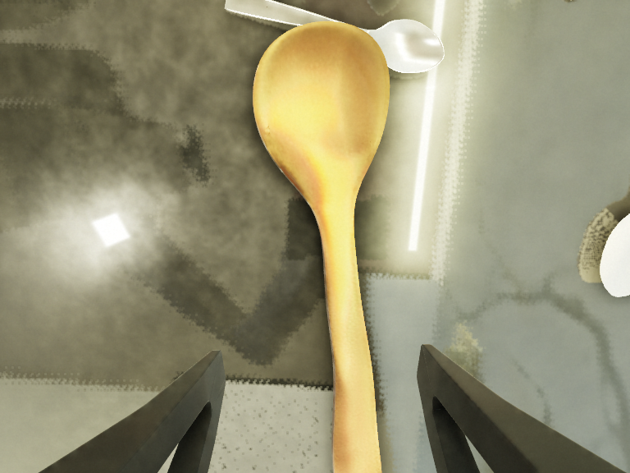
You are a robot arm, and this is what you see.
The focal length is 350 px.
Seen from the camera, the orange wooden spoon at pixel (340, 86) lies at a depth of 17.1cm.
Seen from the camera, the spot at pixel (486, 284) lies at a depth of 20.5cm.
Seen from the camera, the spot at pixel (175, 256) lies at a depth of 21.4cm.
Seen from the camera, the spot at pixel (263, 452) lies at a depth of 24.4cm.
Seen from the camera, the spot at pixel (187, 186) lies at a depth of 20.4cm.
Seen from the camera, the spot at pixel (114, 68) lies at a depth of 19.1cm.
